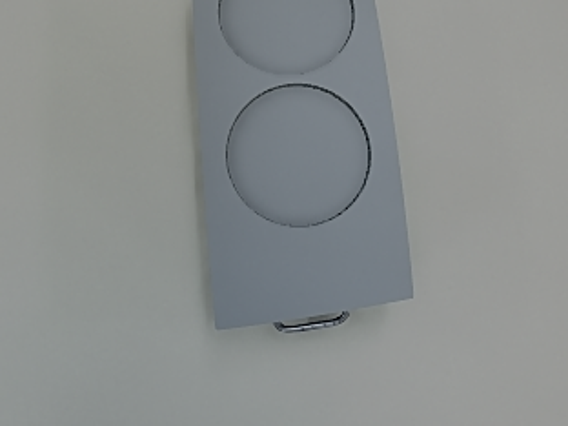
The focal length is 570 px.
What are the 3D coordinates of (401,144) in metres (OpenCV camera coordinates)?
(0.087, -0.050, 0.416)

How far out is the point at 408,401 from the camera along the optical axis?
40.4cm

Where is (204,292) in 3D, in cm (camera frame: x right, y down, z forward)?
(-5.6, 5.7, 40.3)

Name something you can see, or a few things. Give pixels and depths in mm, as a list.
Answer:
- grey box [292, 230]: 342 mm

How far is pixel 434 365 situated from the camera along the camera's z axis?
406mm

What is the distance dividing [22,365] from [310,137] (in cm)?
27.3

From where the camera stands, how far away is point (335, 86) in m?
0.348

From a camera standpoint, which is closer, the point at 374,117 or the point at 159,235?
the point at 374,117

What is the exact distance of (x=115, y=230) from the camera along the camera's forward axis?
40.3cm

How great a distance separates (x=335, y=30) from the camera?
0.354 metres

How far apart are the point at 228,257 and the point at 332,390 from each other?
139mm

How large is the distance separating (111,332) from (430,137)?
27.6 cm

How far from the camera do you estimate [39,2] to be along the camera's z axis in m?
0.412

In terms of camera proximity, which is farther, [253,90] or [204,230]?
[204,230]

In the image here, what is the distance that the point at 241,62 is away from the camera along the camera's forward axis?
347 millimetres

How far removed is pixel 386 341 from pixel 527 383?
122 millimetres

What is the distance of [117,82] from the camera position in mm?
410
